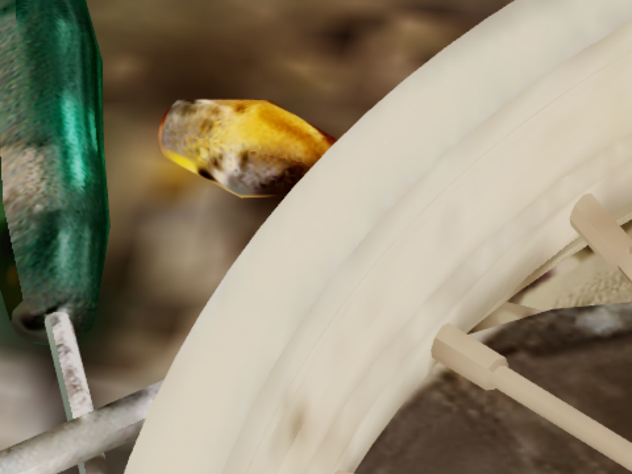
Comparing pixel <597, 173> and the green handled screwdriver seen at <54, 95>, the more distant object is the green handled screwdriver seen at <54, 95>.
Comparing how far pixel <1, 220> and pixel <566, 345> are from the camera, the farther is pixel <1, 220>.
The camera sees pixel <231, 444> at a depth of 58 cm.
